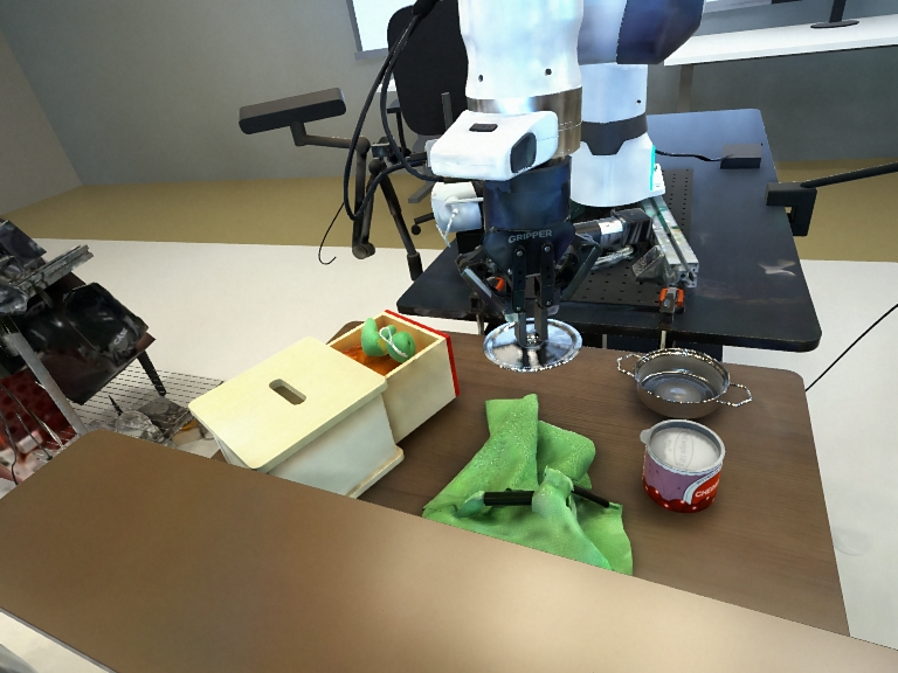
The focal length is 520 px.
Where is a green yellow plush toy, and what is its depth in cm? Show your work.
Position in the image: (372, 345)
Opposite edges: (361, 333), (414, 352)
Apparent size = sqrt((414 - 361)^2 + (352 - 333)^2) = 56 px
Physical size ≈ 6.5 cm
Depth = focal length * physical size / apparent size = 520 * 6.5 / 56 = 60.4 cm
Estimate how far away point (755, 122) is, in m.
1.427
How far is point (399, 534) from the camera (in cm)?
34.8
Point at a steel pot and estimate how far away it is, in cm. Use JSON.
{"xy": [689, 375], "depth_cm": 62.9}
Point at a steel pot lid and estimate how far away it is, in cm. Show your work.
Position in the image: (561, 341)
Opposite edges: (483, 344), (582, 344)
Apparent size = 582 - 483 = 99 px
Physical size ≈ 9.8 cm
Depth = focal length * physical size / apparent size = 520 * 9.8 / 99 = 51.5 cm
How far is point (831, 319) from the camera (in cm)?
183.9
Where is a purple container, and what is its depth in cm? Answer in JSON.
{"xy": [679, 484], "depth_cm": 45.7}
